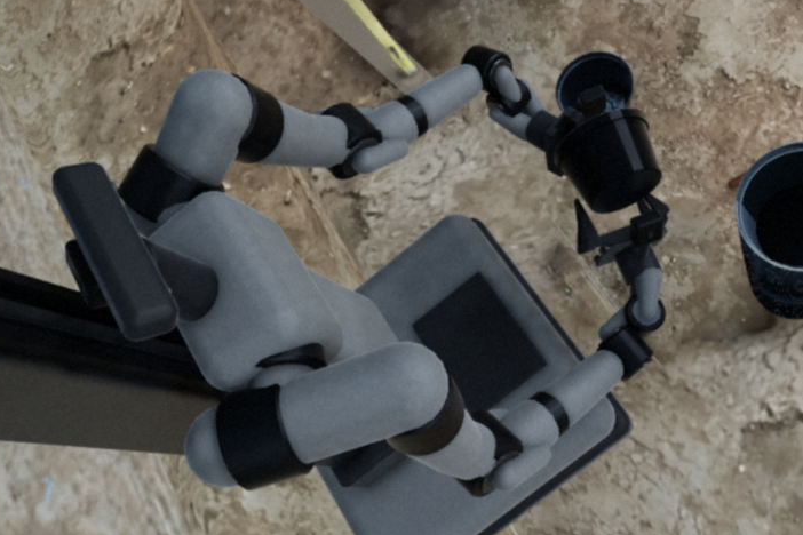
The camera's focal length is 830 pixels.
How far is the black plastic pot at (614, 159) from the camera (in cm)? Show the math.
Physical size ≈ 12.4 cm
Edge pixels: (571, 181), (651, 141)
Size in pixels = √((651 - 571)² + (181 - 141)²) = 89 px
Depth = focal length × physical size / size in pixels = 830 × 12.4 / 89 = 115.6 cm
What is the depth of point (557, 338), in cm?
135.6
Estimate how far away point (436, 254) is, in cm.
143.7
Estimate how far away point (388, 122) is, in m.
1.168
